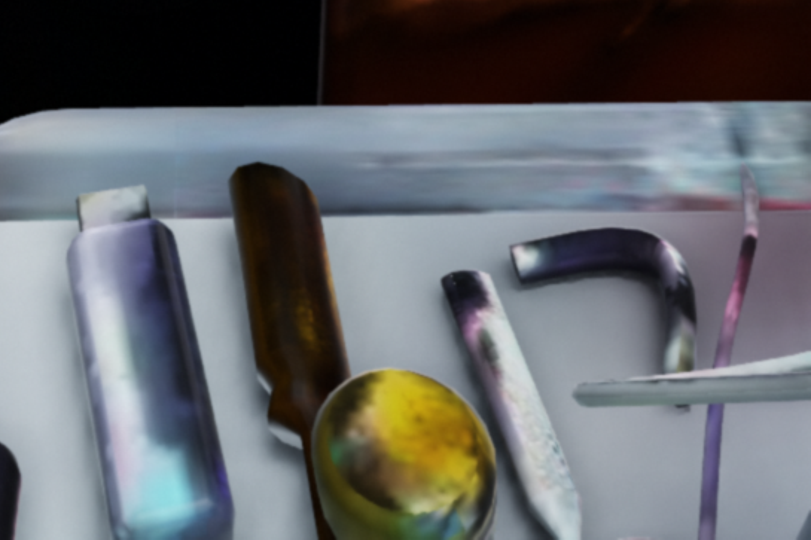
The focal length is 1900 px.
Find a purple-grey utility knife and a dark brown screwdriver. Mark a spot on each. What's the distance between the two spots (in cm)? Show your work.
Purple-grey utility knife: at (159, 494), depth ~ 33.7 cm
Dark brown screwdriver: at (283, 231), depth ~ 37.7 cm
Gap across the image ~ 5.0 cm
Depth gap = 37.7 - 33.7 = 4.0 cm
Straight-line distance = sqrt(gap across the image**2 + depth gap**2) = sqrt(5.0**2 + 4.0**2) = 6.4 cm
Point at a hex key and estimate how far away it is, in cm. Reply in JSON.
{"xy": [680, 347], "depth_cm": 37.3}
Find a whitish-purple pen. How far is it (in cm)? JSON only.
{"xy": [539, 442], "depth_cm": 35.7}
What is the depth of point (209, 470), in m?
0.341
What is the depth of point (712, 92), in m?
0.783
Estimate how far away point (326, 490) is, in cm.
32.9
